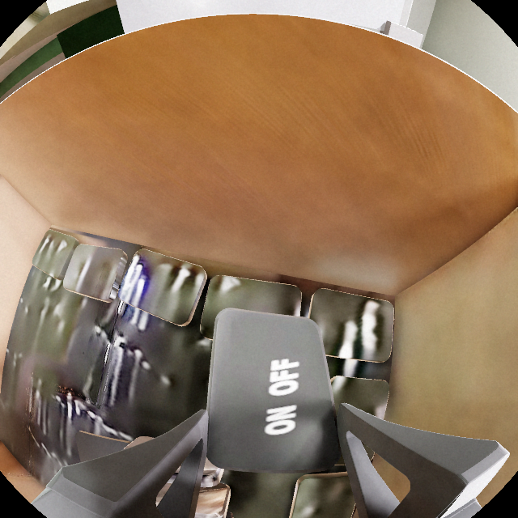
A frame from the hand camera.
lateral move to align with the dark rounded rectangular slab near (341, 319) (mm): right: 69
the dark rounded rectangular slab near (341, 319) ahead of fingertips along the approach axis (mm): 110
